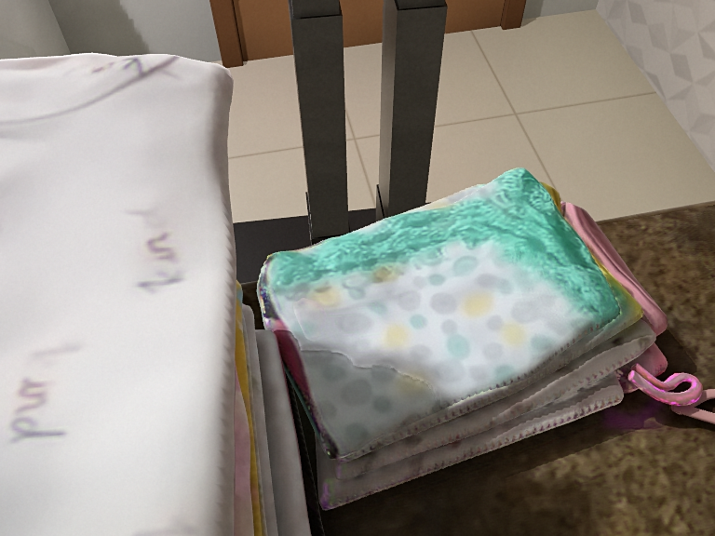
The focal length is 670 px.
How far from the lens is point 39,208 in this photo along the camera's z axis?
165mm

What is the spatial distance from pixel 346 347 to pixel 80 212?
0.531 ft

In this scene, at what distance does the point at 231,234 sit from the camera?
0.561ft

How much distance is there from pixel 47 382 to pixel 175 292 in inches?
1.30

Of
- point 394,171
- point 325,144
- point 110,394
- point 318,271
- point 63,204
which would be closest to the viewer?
point 110,394

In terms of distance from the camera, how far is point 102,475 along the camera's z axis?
128 millimetres

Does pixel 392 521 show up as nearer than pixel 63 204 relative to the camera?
No

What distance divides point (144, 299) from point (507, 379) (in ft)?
0.614

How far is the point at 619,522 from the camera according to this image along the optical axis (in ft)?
0.994

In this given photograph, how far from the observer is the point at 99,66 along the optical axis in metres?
0.182

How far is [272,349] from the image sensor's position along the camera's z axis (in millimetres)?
298

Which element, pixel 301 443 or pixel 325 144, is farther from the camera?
pixel 325 144

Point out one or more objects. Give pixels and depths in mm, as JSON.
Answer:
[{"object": "burp cloth", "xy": [502, 301], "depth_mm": 319}, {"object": "dotted cloths", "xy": [331, 489], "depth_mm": 289}]

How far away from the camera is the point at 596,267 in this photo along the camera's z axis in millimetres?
323

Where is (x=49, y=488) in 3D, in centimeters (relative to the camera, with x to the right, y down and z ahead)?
(-5.9, 4.2, 12.7)

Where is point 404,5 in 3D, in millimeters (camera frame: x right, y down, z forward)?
(41, -232, 589)

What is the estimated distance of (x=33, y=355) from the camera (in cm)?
14.7

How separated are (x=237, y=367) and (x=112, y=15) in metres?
1.811
